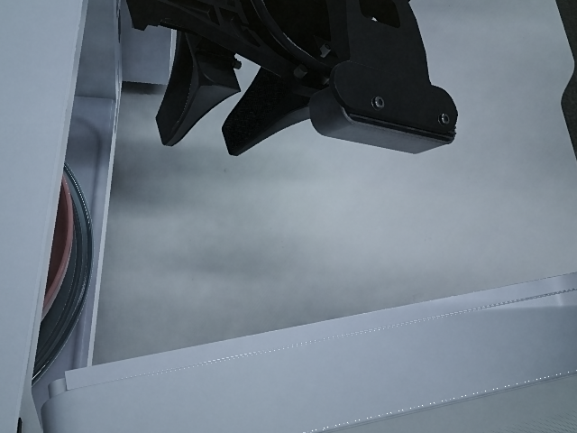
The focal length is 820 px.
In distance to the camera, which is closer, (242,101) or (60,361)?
(60,361)

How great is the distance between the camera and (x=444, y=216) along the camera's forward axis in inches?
23.44

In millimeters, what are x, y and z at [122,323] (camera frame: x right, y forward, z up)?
(-104, 509, -67)

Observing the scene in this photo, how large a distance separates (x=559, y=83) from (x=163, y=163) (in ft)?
1.129

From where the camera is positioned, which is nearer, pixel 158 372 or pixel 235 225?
pixel 158 372

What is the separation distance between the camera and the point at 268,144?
1.992ft

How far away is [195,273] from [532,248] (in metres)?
0.243

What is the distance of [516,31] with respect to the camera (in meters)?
0.721

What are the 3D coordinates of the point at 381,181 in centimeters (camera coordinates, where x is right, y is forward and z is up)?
(6.9, 60.4, 2.6)

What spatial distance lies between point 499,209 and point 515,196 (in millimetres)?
20

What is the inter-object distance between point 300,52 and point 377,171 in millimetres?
263

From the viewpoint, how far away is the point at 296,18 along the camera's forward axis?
0.381m

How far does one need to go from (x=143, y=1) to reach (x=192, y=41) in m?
0.040

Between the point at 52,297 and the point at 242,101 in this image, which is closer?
the point at 52,297

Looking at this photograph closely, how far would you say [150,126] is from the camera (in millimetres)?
599

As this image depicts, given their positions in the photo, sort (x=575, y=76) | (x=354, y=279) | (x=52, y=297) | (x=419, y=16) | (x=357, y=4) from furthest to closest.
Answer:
(x=575, y=76) → (x=419, y=16) → (x=354, y=279) → (x=52, y=297) → (x=357, y=4)

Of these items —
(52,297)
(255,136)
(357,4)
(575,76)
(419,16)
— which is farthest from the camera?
(575,76)

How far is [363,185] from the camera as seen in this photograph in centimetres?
60.0

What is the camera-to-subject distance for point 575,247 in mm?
598

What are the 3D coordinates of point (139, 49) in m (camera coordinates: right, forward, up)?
(-0.105, 0.572, 0.117)

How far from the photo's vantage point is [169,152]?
1.932 ft

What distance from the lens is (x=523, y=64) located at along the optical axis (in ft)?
2.292

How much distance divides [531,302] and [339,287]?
297 mm
